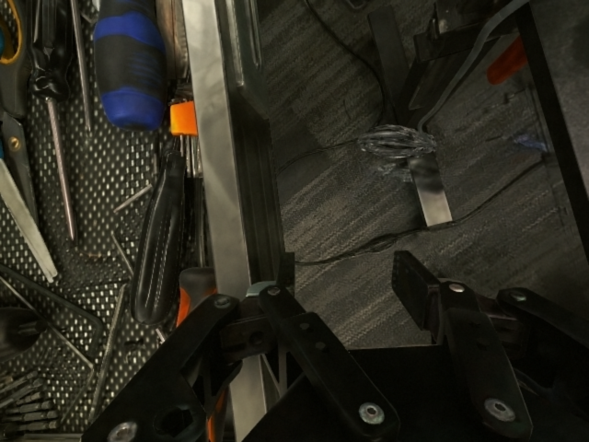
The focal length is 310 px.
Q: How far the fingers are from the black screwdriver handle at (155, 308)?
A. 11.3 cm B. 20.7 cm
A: A
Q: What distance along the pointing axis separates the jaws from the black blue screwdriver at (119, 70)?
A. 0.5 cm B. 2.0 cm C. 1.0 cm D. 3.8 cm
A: D
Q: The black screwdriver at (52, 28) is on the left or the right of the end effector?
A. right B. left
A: B
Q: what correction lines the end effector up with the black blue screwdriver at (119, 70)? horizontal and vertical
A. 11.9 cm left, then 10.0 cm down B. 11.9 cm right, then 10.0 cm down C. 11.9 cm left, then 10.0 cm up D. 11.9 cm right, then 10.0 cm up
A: C
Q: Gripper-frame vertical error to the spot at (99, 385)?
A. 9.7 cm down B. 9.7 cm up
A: A
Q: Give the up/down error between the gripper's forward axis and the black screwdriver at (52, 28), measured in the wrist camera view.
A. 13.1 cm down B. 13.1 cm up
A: B
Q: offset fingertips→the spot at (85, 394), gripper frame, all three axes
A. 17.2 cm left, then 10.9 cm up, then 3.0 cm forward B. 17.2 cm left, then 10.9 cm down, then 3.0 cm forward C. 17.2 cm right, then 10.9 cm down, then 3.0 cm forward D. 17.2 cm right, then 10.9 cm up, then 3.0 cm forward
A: B
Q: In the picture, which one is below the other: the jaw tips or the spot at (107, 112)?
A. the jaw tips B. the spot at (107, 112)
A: A
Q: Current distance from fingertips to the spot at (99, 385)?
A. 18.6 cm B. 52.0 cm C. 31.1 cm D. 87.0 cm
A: A
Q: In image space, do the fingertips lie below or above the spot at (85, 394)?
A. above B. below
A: A
